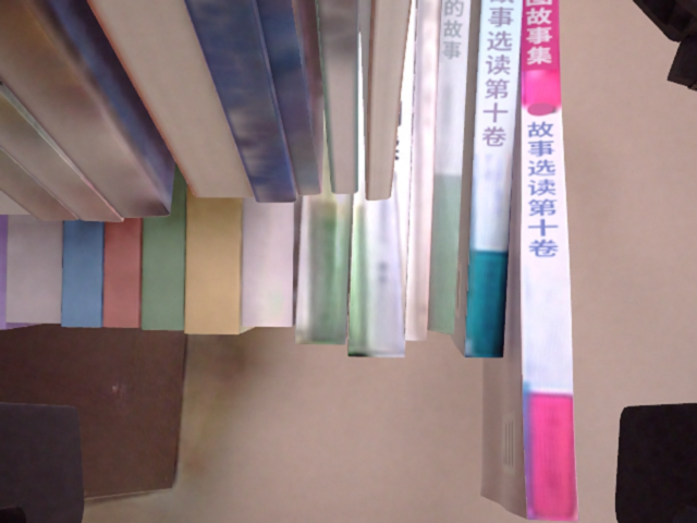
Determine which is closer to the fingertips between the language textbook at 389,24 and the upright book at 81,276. language textbook
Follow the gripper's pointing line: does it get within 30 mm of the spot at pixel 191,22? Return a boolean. false
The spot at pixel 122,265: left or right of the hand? left
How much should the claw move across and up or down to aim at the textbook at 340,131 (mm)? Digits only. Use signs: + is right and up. [-2, 43]
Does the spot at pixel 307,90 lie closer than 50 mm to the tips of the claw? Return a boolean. false
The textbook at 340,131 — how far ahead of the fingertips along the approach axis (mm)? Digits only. 69
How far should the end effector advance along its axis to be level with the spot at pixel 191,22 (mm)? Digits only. 32
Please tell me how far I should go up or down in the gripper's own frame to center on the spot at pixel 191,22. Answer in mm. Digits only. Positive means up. 58
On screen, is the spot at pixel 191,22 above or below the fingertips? above
